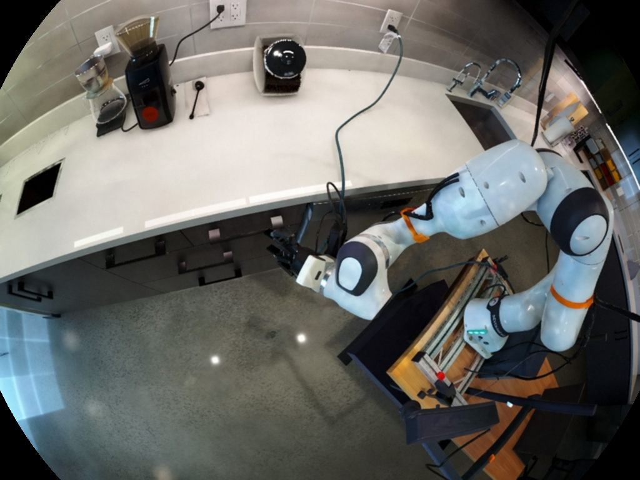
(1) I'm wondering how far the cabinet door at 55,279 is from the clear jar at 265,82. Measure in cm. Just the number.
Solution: 104.4
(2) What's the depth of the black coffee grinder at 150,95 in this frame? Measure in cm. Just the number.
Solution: 47.7
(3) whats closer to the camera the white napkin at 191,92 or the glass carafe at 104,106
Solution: glass carafe
